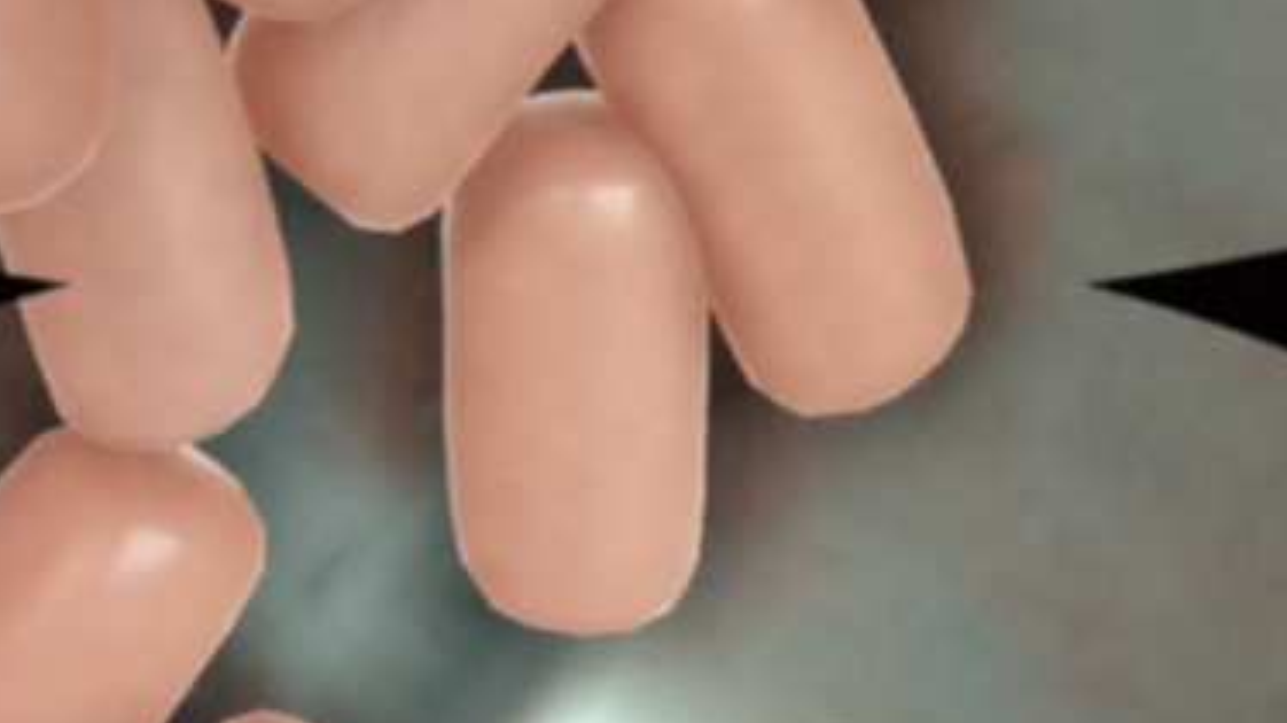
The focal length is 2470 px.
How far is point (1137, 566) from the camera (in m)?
0.183
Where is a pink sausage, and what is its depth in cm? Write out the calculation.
Position in the image: (538, 414)
Edge pixels: (571, 90), (581, 636)
Span in pixels = √((581 − 571)² + (636 − 90)²) = 546 px
Real span ≈ 3.9 cm
Depth = focal length × real span ÷ span in pixels = 2470 × 3.9 ÷ 546 = 17.6 cm
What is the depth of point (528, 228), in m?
0.168
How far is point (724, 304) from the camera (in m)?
0.176
